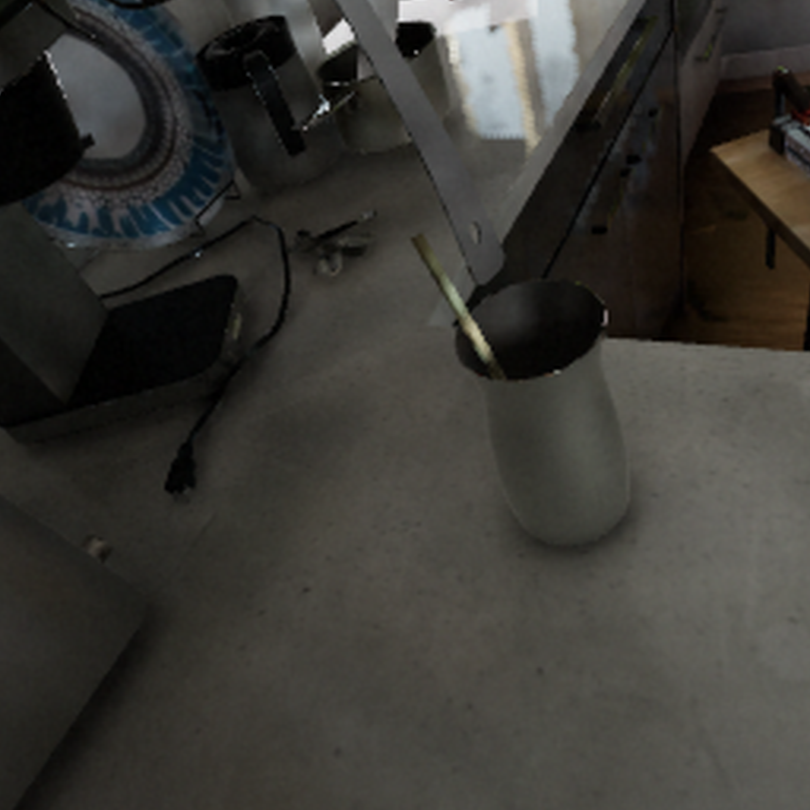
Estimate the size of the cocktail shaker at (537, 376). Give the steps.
Physical size ≈ 16.9 cm
Endpoints: (523, 282), (564, 543)
Size in the image = sqrt((564 - 523)^2 + (543 - 282)^2) = 264 px
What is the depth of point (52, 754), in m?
0.478
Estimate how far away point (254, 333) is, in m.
0.746
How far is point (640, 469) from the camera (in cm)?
47.9
